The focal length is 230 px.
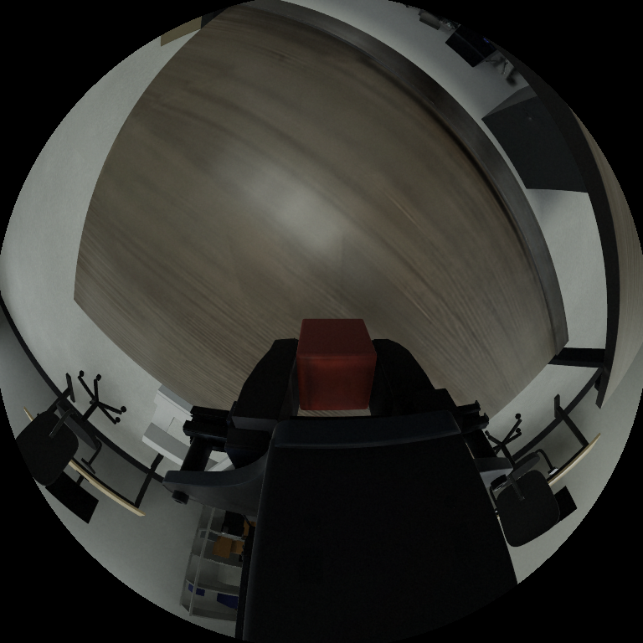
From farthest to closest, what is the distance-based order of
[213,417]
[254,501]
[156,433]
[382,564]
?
[156,433] → [213,417] → [254,501] → [382,564]

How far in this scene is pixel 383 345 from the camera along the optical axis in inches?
3.52

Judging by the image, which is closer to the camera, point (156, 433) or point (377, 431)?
point (377, 431)

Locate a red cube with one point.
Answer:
(333,377)

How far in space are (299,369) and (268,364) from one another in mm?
13

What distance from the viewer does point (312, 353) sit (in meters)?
0.079

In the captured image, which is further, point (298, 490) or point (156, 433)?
point (156, 433)

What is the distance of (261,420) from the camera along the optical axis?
0.161 ft

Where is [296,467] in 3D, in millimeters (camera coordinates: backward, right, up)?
(-23, -3, -17)

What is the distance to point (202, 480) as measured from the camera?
1.46 inches

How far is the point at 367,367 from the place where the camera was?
8.0 cm

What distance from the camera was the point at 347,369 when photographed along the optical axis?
8.0cm

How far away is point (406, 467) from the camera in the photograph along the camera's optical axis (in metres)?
0.022

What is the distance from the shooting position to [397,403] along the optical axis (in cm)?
6.2

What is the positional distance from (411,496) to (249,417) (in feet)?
0.134

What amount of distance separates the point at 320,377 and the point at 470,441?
5.9cm

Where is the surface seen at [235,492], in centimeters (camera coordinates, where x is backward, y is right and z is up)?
(-3.5, -1.8, -3.6)
